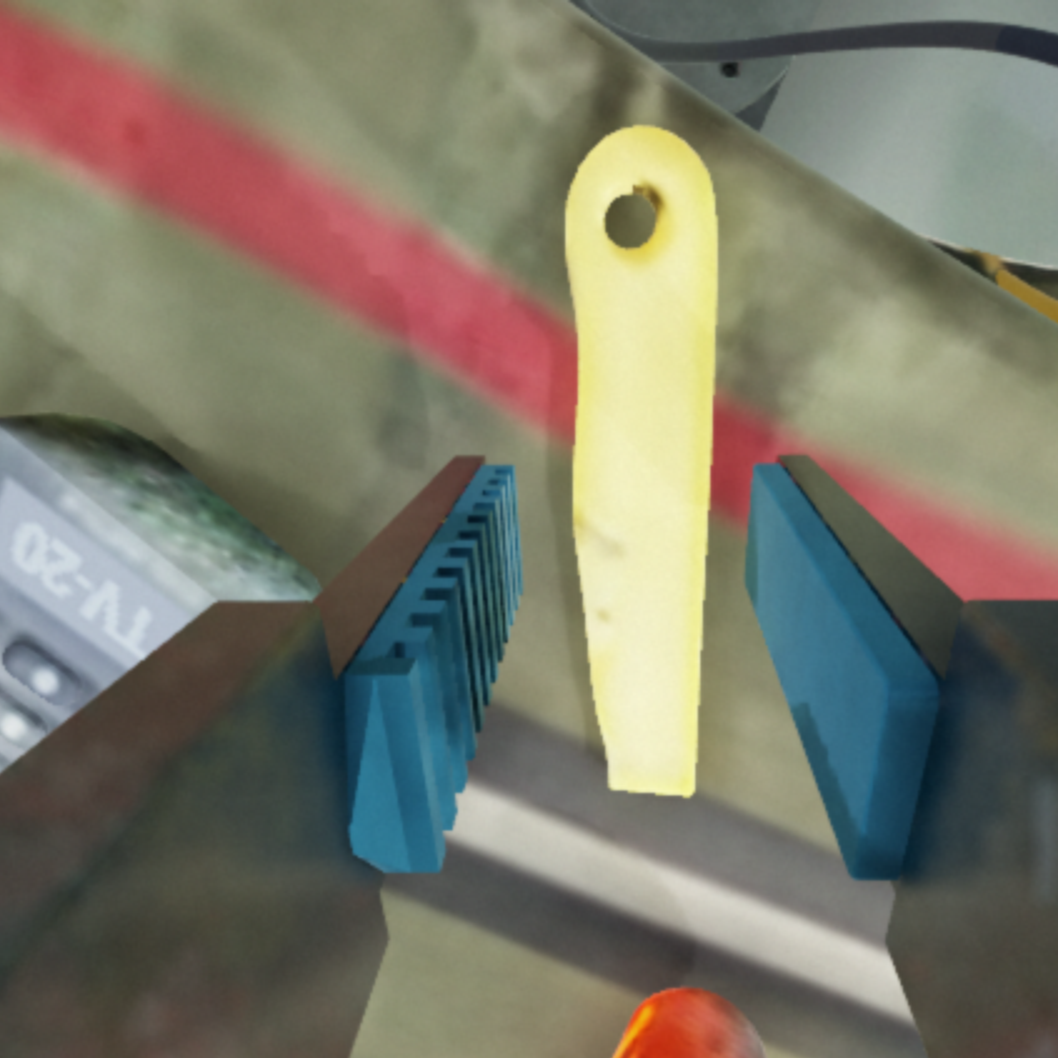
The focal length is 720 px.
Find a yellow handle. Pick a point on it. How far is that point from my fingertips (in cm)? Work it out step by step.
Where the fingertips would meet: pixel (630, 524), depth ≈ 8.8 cm
Yellow handle: pixel (654, 536), depth ≈ 9.7 cm
Ahead = object depth - fingertip depth = 9.7 - 8.8 = 0.9 cm
Right of the fingertips ≈ 0.3 cm
Down from the fingertips ≈ 0.1 cm
Straight-line distance = √(ahead² + right² + down²) = √(0.9² + 0.3² + 0.1²) = 1.0 cm
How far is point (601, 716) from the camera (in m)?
0.105
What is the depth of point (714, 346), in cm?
9.1
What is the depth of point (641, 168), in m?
0.085
